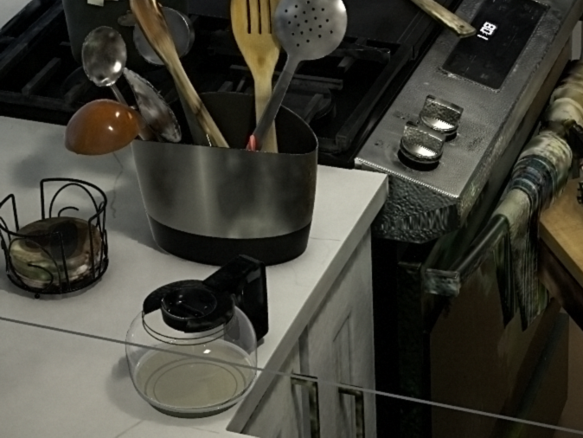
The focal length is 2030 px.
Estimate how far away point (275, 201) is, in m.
2.178
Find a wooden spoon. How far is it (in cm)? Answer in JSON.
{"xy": [146, 22], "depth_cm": 220.4}
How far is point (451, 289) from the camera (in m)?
2.444
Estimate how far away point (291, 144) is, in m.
2.240
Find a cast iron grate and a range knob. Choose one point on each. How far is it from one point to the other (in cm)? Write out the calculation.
Cast iron grate: pixel (361, 112), depth ≈ 245.5 cm
Range knob: pixel (418, 149), depth ≈ 240.5 cm
Offset across the image ≈ 7.9 cm
Depth offset = 245.5 - 240.5 = 5.0 cm
Total distance = sqrt(offset across the image^2 + depth offset^2) = sqrt(7.9^2 + 5.0^2) = 9.3 cm
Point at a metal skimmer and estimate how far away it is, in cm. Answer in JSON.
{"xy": [337, 6], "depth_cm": 219.7}
